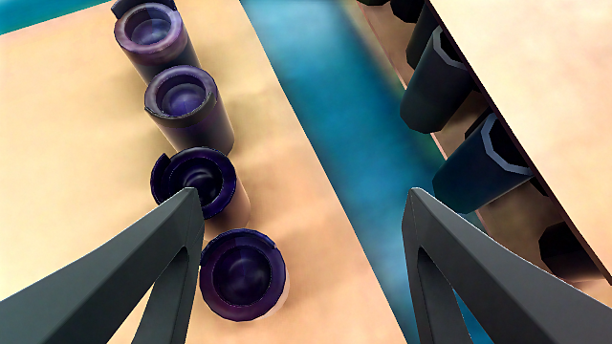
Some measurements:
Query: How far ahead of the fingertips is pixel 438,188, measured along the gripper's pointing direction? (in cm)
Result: Roughly 6.6 cm.
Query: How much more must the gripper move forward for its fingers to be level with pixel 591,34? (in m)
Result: Roughly 0.080 m.
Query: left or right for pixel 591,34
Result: Right.
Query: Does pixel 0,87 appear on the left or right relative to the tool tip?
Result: Left.
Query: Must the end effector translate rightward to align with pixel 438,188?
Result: Yes.
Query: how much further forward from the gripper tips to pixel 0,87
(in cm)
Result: Roughly 12.0 cm.
